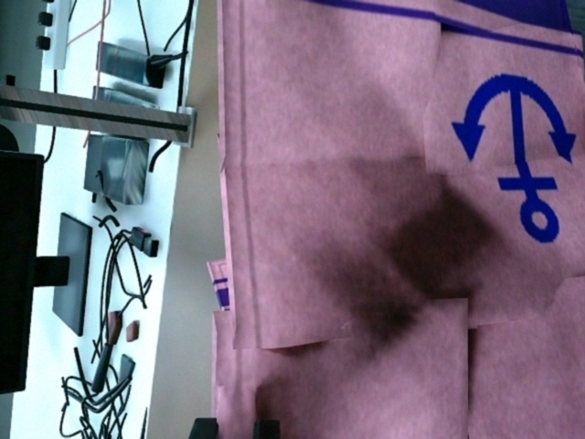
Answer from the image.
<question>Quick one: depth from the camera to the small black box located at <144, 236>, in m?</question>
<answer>0.906</answer>
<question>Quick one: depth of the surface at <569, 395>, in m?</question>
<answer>0.219</answer>
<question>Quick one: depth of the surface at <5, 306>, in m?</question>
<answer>1.085</answer>
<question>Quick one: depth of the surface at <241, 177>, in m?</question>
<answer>0.194</answer>
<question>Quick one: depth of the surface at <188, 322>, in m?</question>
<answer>0.812</answer>
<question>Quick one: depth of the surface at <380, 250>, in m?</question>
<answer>0.205</answer>
